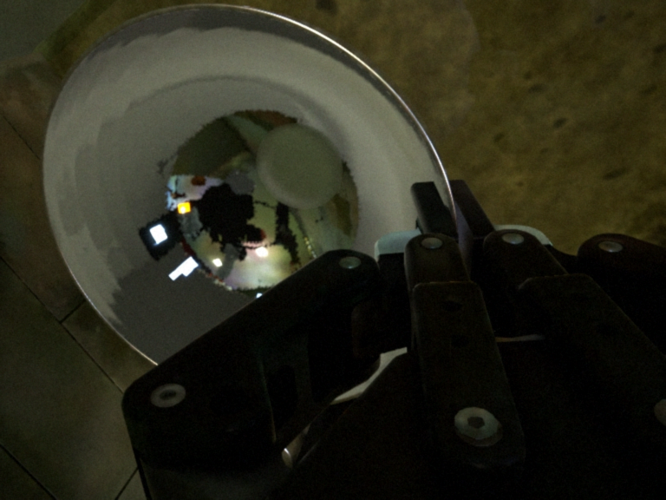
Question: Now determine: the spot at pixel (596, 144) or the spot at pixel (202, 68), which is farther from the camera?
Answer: spot at pixel (596, 144)

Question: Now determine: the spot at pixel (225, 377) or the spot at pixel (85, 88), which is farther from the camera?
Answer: spot at pixel (85, 88)

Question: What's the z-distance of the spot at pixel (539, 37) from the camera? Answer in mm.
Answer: 230

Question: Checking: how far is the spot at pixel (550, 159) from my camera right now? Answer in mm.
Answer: 251

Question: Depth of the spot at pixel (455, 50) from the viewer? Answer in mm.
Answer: 240

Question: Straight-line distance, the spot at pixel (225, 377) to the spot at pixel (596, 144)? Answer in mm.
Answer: 209

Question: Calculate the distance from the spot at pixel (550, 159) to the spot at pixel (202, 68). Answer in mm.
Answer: 152

